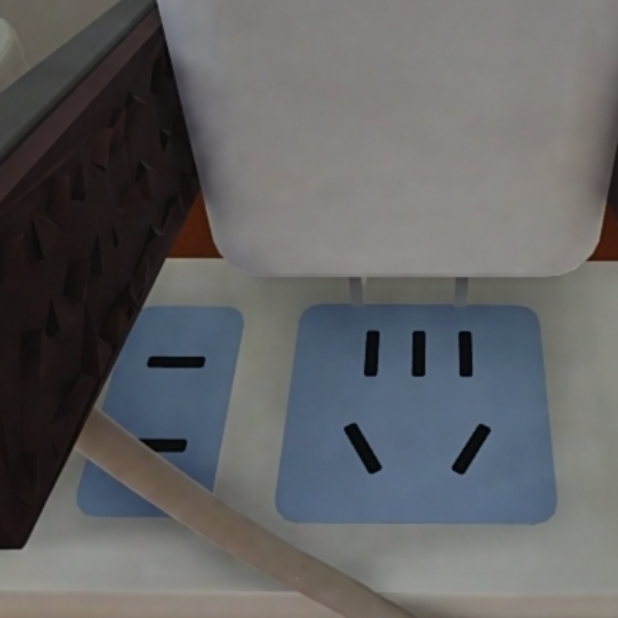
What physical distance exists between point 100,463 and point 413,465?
0.132 ft

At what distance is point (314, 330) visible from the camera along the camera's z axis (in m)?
0.129

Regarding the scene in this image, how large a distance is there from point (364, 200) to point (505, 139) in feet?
0.049

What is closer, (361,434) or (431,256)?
(431,256)

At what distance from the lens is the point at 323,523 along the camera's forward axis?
0.363ft

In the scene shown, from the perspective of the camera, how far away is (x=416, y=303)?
0.130m

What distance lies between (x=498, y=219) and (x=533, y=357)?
0.040 metres

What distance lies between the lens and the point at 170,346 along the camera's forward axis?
0.425 ft

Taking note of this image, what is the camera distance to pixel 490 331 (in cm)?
12.5

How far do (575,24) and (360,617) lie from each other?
6.7 centimetres

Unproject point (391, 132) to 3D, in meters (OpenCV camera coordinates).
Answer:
(0.007, -0.016, 0.080)

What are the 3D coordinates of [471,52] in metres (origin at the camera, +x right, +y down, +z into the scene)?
(0.013, -0.021, 0.073)

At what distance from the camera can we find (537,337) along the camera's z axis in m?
0.124

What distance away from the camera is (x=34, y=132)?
0.205 feet

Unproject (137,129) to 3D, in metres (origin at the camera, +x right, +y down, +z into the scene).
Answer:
(-0.014, -0.015, 0.077)

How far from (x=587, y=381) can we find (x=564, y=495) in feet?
0.056

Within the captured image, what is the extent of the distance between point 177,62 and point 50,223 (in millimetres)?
27

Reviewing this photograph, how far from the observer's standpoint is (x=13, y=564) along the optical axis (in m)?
0.112

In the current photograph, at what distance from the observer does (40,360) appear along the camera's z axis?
0.057m
